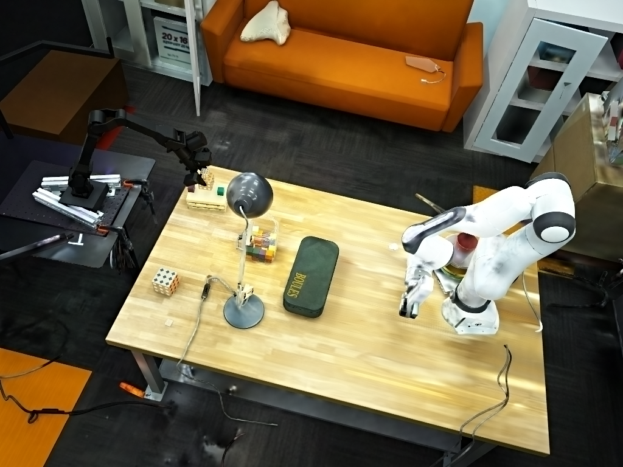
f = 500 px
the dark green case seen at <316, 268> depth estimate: 1.91 m.
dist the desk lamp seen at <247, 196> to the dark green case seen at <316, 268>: 0.48 m.
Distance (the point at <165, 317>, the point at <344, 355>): 0.66 m.
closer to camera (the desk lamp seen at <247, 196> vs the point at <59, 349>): The desk lamp seen at <247, 196>.
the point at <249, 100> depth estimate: 3.71 m.
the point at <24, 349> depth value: 2.42 m.
